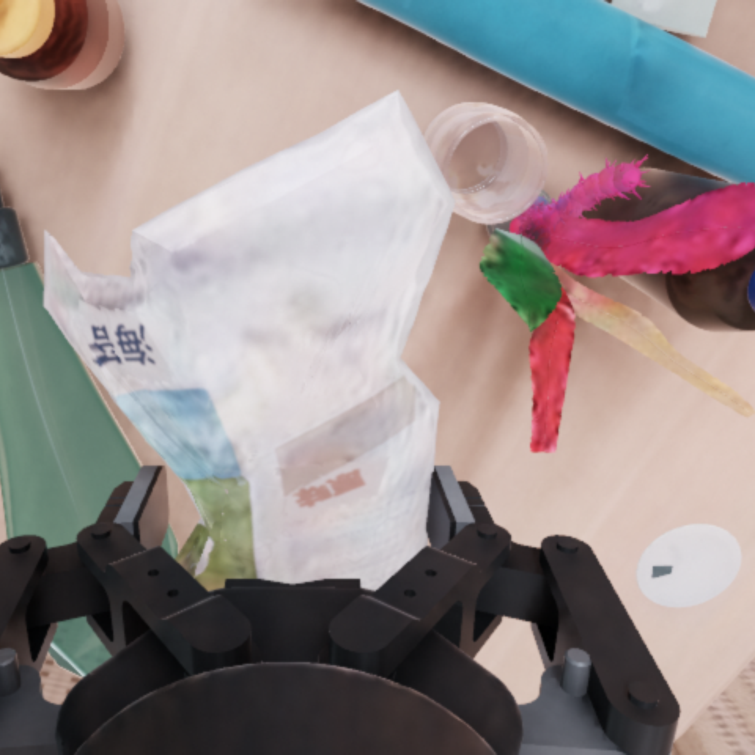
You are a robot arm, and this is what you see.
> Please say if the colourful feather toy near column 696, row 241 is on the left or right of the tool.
The colourful feather toy is positioned to the gripper's right.
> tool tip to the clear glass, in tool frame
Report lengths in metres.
The move that takes the tool tip to the clear glass, in its own frame, is 0.100 meters to the right, 0.098 meters up and 0.185 meters forward.
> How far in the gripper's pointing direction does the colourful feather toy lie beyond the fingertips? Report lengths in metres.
To be level with the colourful feather toy, the gripper must still advance 0.068 meters.
